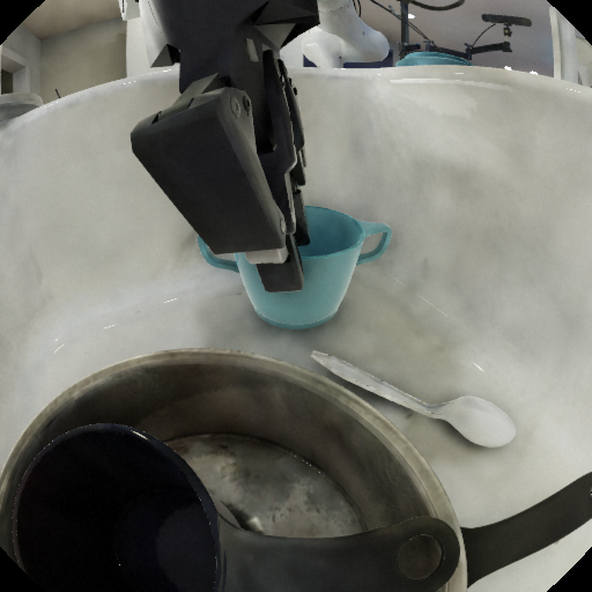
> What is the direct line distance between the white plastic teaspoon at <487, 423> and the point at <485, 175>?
15.0 centimeters
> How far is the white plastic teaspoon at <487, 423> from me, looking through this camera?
11.2 centimeters
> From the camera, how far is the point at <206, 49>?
5.4 centimeters
